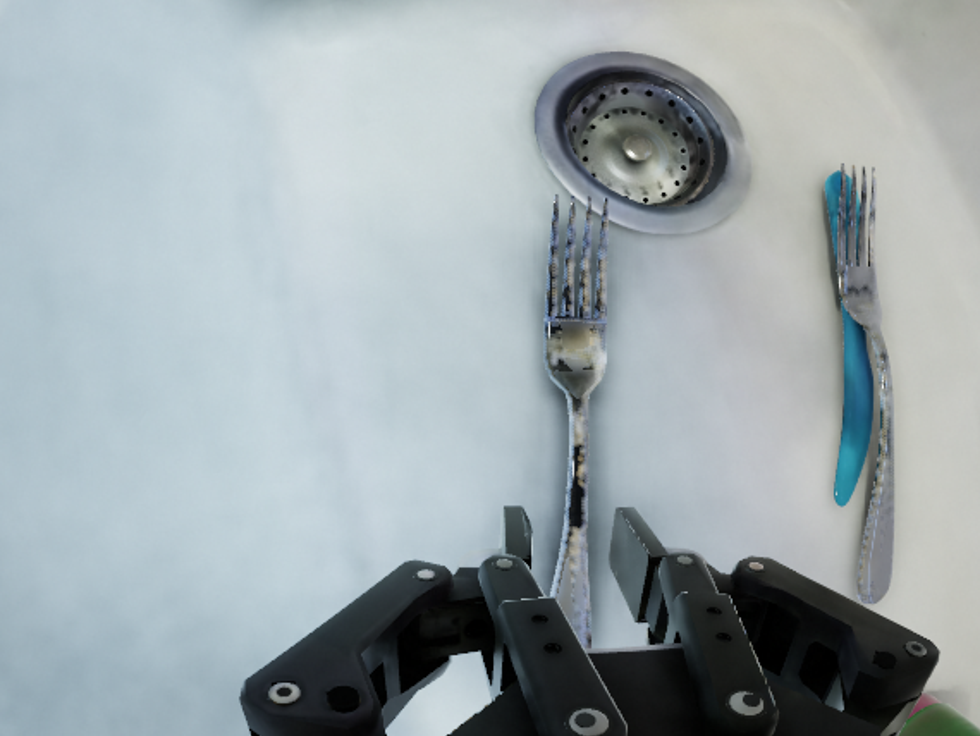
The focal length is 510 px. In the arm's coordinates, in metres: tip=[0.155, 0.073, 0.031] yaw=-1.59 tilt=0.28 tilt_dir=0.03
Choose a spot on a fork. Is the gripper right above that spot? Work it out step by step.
Fork: pixel (578, 353)
Going straight down, the gripper lands at: (553, 519)
Error right in the picture ≈ 0.008 m
Error up in the picture ≈ 0.067 m
Picture right, in the arm's axes = (cos(yaw), sin(yaw)) = (cos(-1.59), sin(-1.59)) = (-0.019, -1.000)
Picture up, in the arm's axes = (-sin(yaw), cos(yaw)) = (1.000, -0.019)
Move = error right × picture right + error up × picture up = 0.008 × (-0.019, -1.000) + 0.067 × (1.000, -0.019) = (0.067, -0.009) m
Goal = tip + move = (0.155, 0.073) + (0.067, -0.009) = (0.222, 0.064) m
Distance to move = √(0.067² + (-0.009)²) = 0.068 m
Lined up (within 0.02 m)? 0.068 ≥ 0.02, so no
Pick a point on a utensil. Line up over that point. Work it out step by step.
Utensil: pixel (858, 432)
Going straight down, the gripper lands at: (553, 519)
Error right in the picture ≈ 0.146 m
Error up in the picture ≈ 0.038 m
Picture right, in the arm's axes = (cos(yaw), sin(yaw)) = (cos(-1.59), sin(-1.59)) = (-0.019, -1.000)
Picture up, in the arm's axes = (-sin(yaw), cos(yaw)) = (1.000, -0.019)
Move = error right × picture right + error up × picture up = 0.146 × (-0.019, -1.000) + 0.038 × (1.000, -0.019) = (0.035, -0.147) m
Goal = tip + move = (0.155, 0.073) + (0.035, -0.147) = (0.190, -0.074) m
Distance to move = √(0.035² + (-0.147)²) = 0.151 m
Lined up to begin with (within 0.02 m)? 0.151 ≥ 0.02, so no
